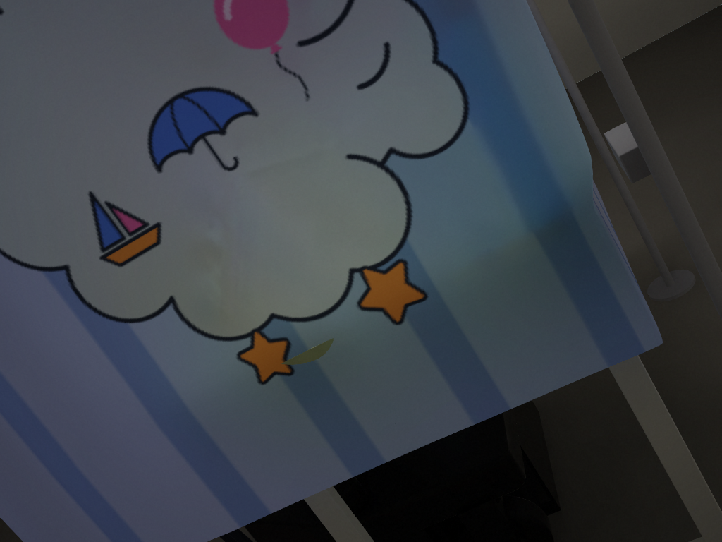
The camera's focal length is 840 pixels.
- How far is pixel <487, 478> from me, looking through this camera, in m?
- 1.43 m
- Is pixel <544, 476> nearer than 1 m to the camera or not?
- no
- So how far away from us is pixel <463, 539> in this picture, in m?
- 1.51 m
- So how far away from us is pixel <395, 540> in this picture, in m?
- 1.51 m
